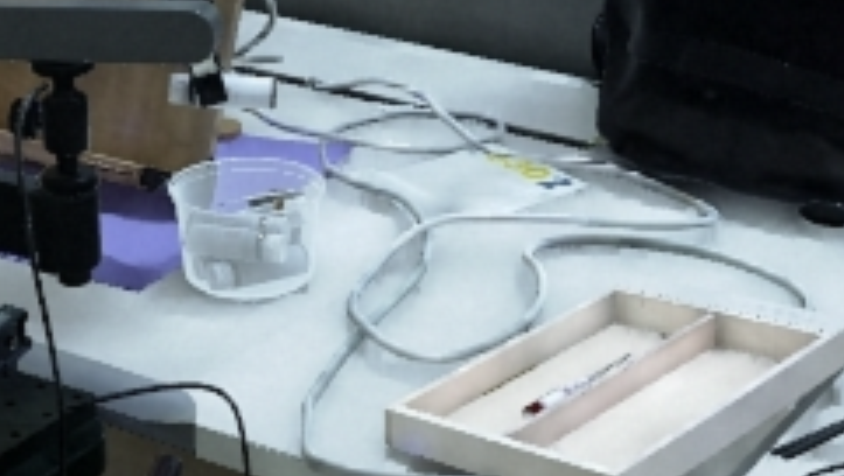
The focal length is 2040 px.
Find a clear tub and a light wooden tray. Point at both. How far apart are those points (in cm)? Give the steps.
Clear tub: at (218, 257), depth ≈ 149.9 cm
Light wooden tray: at (688, 376), depth ≈ 138.0 cm
Gap in the image plane ≈ 33.6 cm
Depth gap = 149.9 − 138.0 = 11.9 cm
Straight-line distance = √(gap in the image plane² + depth gap²) = √(33.6² + 11.9²) = 35.6 cm
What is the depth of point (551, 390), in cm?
137.8
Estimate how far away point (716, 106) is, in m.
1.688
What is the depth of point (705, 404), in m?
1.337
